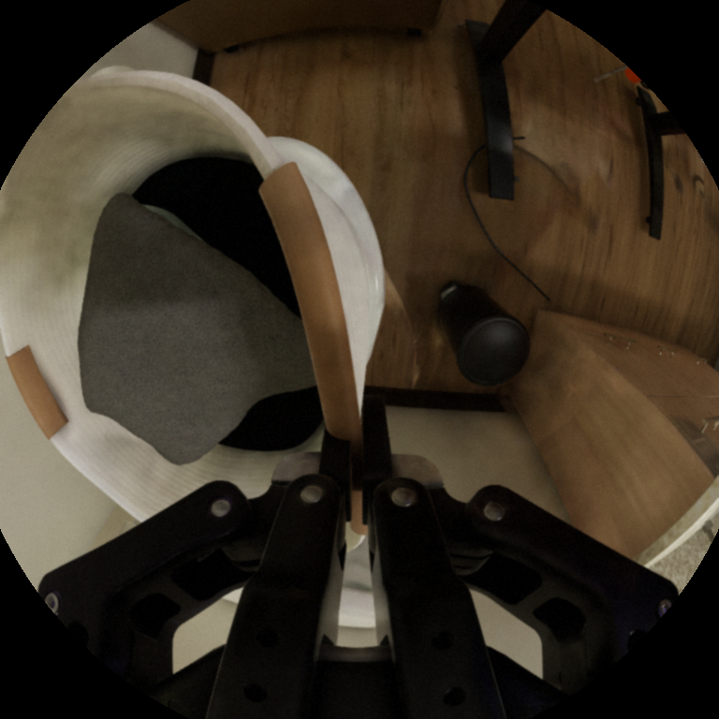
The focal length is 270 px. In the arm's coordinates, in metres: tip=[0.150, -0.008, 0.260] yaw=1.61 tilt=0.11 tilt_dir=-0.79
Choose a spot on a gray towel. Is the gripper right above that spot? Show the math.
Gray towel: at (207, 333)
Spot straight below the gripper: (377, 263)
Gap right in the picture ≈ -0.108 m
Gap up in the picture ≈ 0.000 m
Picture right, in the arm's axes = (cos(yaw), sin(yaw)) = (cos(1.61), sin(1.61)) = (-0.039, 0.999)
Picture up, in the arm's axes = (-sin(yaw), cos(yaw)) = (-0.999, -0.039)
Move = gap right · picture right + gap up · picture up = -0.108 · (-0.039, 0.999) + 0.000 · (-0.999, -0.039) = (0.004, -0.108) m
New position = tip + move = (0.150, -0.008) + (0.004, -0.108) = (0.154, -0.116) m
Distance to move = √(0.004² + (-0.108)²) = 0.108 m
Lined up (within 0.02 m)? 0.108 ≥ 0.02, so no
